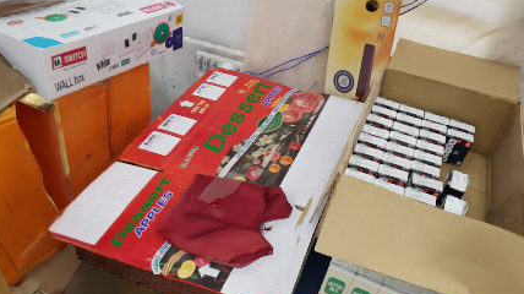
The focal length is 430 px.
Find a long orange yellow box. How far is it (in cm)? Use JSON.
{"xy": [358, 6], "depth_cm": 90.7}
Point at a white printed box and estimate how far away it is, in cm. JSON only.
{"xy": [98, 38], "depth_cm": 69.7}
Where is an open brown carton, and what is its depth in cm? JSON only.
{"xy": [458, 262], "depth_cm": 51.8}
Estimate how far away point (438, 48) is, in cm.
93.4
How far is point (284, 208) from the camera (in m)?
0.704
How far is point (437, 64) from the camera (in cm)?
88.8
